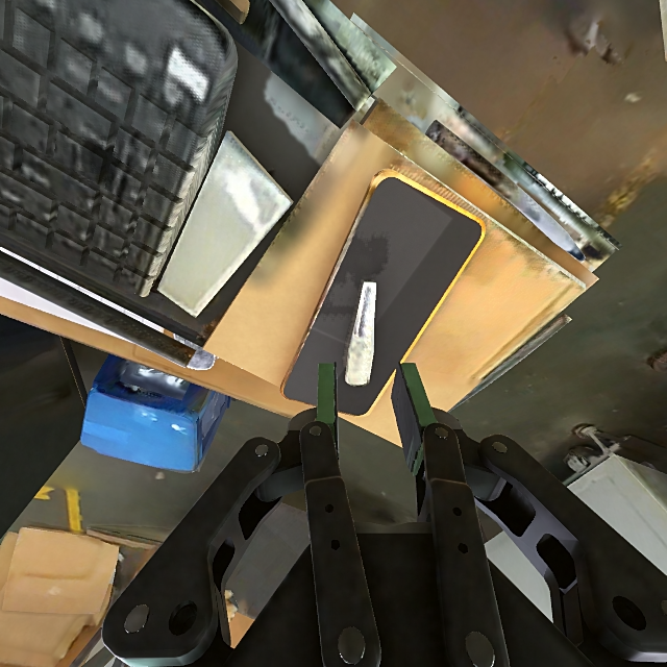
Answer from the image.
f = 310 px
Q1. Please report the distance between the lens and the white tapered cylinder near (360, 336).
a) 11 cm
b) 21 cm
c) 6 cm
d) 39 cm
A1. b

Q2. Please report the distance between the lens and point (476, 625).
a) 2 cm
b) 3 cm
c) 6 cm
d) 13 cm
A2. c

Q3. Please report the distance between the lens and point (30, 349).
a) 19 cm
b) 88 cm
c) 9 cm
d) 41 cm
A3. b

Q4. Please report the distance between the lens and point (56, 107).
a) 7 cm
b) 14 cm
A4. b

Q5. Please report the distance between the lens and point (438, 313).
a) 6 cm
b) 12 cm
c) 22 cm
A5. c

